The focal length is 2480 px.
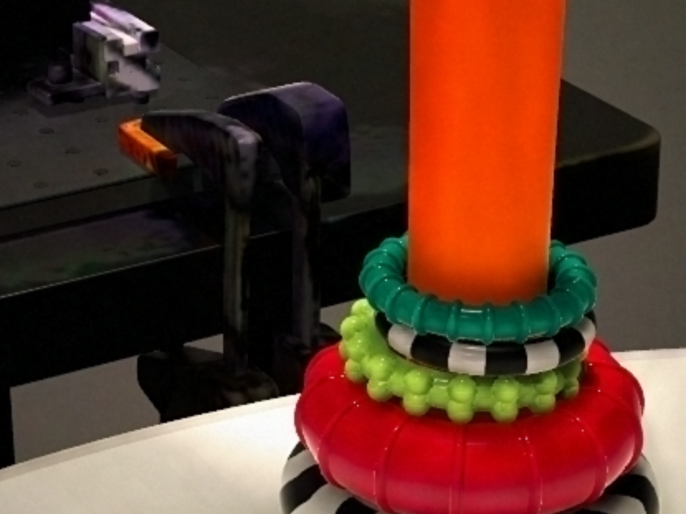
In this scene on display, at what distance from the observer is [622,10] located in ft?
6.683

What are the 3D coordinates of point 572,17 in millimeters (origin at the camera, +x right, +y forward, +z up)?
(190, 2053, 199)

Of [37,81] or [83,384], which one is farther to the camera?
[83,384]

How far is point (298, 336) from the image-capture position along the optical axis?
0.956 metres

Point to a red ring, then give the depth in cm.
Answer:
[524,478], 64.2 cm

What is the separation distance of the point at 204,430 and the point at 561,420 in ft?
0.481

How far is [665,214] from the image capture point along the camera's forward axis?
209.7 centimetres

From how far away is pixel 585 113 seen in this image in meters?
1.057

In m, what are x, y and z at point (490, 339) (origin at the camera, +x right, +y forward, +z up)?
(0.038, 0.638, -0.021)

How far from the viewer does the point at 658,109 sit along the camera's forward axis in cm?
206.1

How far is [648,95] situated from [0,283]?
122.4 cm

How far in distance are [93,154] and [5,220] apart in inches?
2.35

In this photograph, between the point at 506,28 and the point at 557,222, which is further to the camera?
the point at 557,222

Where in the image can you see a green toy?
[567,285]

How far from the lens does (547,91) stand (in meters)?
0.631

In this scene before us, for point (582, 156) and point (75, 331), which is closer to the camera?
point (75, 331)

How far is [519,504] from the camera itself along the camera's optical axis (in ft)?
2.115

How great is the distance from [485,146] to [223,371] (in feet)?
1.098

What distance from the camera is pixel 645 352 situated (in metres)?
0.806
